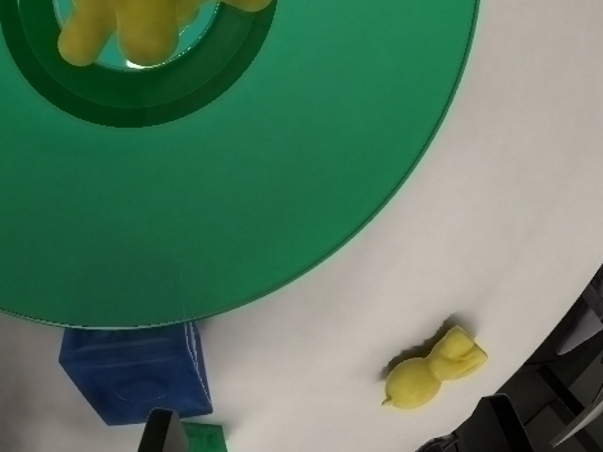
What depth does the camera see the yellow rubber toy at pixel (x=456, y=359) at in cm? Format: JSON
Answer: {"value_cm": 26.8}
What depth does the camera see the point at (x=518, y=286) at in cm? Format: JSON
Answer: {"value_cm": 29.7}
What depth does the camera see the point at (x=243, y=418) at in cm? Format: JSON
Answer: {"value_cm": 27.1}
What depth does the camera see the point at (x=427, y=347) at in cm? Format: JSON
Answer: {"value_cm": 29.4}
